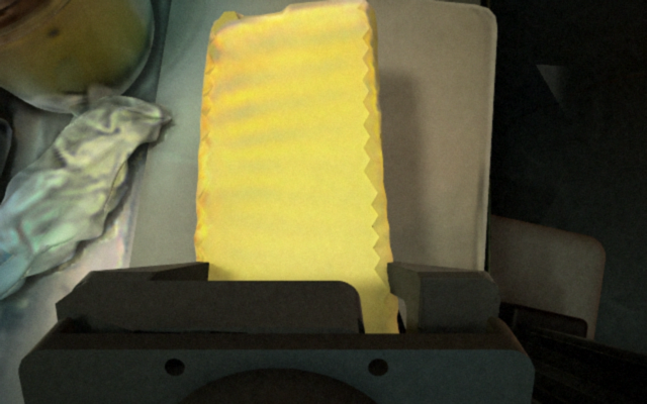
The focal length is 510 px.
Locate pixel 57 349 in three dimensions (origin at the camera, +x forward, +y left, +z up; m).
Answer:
(0.099, 0.052, -0.029)

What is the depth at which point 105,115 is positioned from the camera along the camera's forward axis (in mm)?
285

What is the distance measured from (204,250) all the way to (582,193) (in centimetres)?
114.8

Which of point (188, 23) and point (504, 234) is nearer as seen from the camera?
point (188, 23)

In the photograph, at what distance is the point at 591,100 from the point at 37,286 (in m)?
1.205

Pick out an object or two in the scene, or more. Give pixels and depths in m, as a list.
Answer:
- crumpled rag (57, 200): 0.278 m

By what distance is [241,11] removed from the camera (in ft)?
1.015

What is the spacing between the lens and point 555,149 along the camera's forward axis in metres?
1.155

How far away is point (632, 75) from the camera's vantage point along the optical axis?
1179 millimetres

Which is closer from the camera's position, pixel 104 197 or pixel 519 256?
pixel 104 197

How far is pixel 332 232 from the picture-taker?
172 millimetres

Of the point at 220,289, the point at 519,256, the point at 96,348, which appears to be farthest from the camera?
the point at 519,256

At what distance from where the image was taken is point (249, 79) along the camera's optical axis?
18.6 centimetres

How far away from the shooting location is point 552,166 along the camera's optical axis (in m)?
1.150

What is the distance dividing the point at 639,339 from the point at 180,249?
1.149m

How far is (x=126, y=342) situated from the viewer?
0.102m

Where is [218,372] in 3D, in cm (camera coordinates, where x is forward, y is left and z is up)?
(10.1, 2.1, -3.4)

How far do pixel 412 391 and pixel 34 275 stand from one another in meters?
0.267
